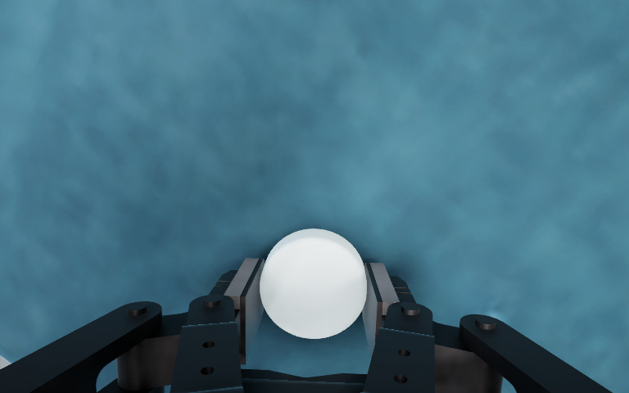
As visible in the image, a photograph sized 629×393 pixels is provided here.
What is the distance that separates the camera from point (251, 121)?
150 mm

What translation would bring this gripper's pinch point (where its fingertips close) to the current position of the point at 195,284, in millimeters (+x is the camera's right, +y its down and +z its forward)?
(-46, -1, 9)

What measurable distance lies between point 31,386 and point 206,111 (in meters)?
0.098

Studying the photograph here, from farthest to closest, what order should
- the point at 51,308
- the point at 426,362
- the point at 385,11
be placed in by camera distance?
the point at 51,308
the point at 385,11
the point at 426,362

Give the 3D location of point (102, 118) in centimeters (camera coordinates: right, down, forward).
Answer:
(-7.6, -2.8, 15.0)

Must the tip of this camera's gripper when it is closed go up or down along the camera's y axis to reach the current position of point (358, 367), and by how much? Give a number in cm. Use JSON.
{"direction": "down", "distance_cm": 3.4}

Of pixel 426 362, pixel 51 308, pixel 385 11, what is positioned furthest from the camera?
pixel 51 308

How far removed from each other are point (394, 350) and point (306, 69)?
3.89 inches

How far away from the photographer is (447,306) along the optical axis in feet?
0.535

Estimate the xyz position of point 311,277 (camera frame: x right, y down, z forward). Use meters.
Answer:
(-0.001, 0.028, 0.147)

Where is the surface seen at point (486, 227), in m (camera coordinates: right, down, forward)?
(0.065, 0.012, 0.156)

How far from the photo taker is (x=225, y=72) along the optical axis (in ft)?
0.480

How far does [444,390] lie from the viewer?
10.8 centimetres

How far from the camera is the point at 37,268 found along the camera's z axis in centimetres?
16.3

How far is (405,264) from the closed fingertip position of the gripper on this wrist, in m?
0.037

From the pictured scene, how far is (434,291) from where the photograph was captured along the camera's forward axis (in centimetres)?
16.2

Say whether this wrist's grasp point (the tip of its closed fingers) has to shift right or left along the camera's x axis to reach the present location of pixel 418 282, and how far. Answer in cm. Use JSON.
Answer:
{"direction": "right", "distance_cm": 4.1}

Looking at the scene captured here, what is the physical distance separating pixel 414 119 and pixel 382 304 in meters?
0.067

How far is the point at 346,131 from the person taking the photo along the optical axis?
150 mm

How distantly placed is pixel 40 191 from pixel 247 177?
3.08 inches

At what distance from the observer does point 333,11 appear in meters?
0.141

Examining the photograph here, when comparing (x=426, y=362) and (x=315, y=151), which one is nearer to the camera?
(x=426, y=362)

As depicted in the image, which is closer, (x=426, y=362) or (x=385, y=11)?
(x=426, y=362)

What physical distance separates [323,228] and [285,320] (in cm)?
3.6

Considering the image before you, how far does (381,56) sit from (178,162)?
8.2cm

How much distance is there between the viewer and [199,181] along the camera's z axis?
6.08 inches
